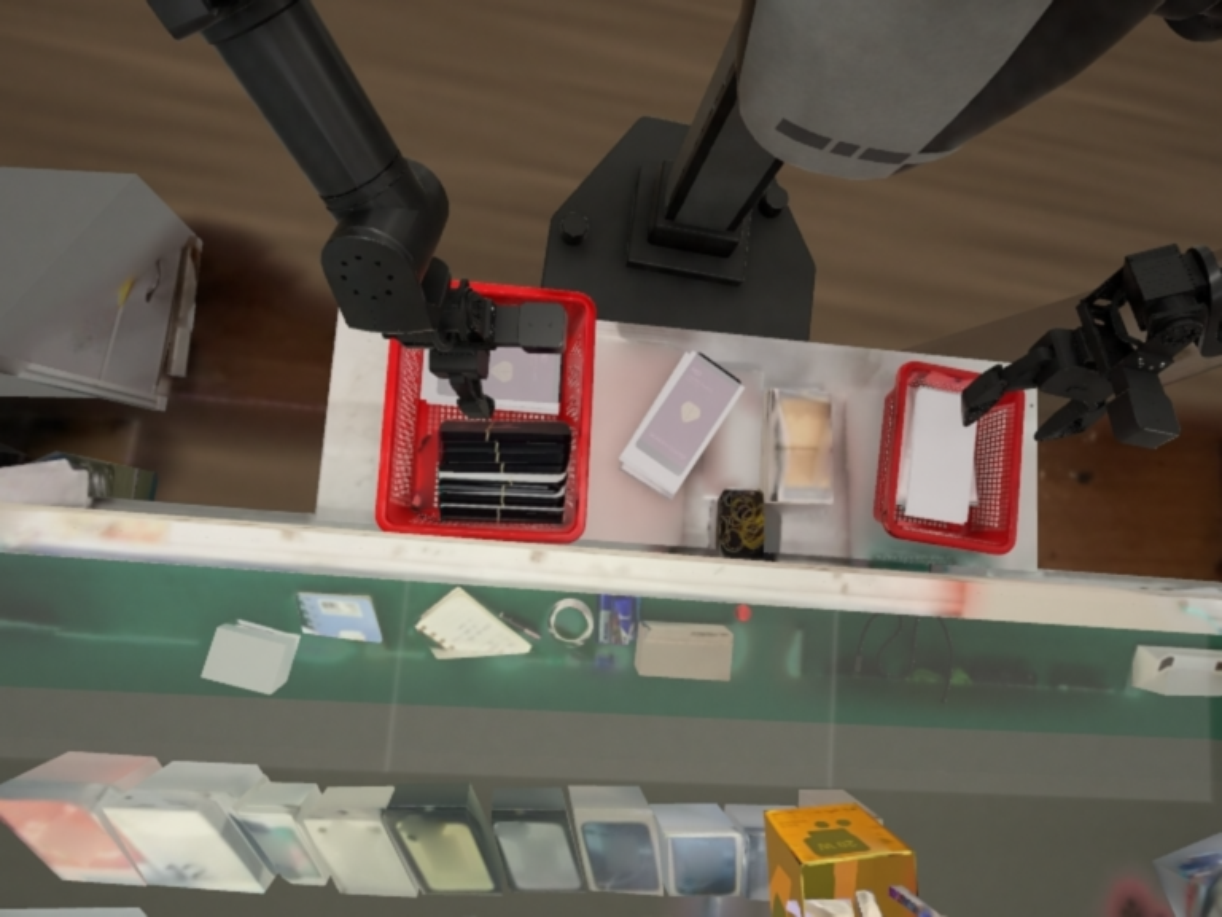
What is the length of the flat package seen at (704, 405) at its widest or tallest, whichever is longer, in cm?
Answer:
17.3 cm
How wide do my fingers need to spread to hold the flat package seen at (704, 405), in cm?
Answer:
8.8 cm
